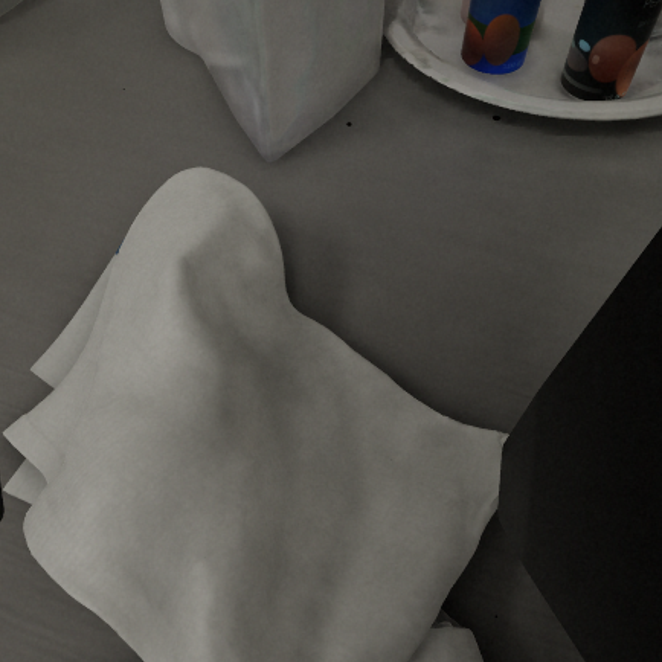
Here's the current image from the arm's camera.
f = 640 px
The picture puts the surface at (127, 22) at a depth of 43.7 centimetres.
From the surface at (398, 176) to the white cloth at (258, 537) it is 22.7 centimetres.
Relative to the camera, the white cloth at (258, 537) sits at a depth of 17.4 centimetres.
